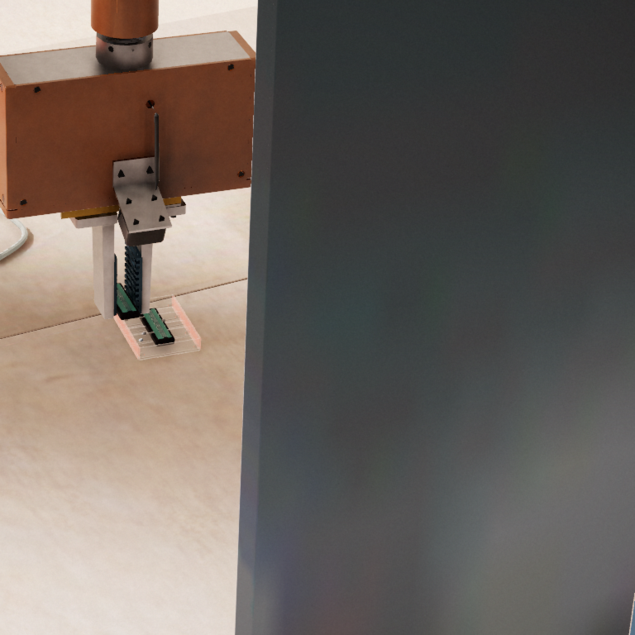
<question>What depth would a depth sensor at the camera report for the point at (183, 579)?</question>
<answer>Somewhere near 1.42 m.</answer>
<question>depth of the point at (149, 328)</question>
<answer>That's 1.63 m.</answer>
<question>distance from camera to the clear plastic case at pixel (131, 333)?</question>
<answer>Maybe 1.62 m.</answer>
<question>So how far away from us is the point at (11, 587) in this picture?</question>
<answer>It's roughly 1.41 m from the lens.</answer>
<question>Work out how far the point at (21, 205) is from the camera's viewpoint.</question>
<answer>1.53 m or so.</answer>
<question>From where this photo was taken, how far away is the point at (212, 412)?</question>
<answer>Depth: 1.56 m.</answer>
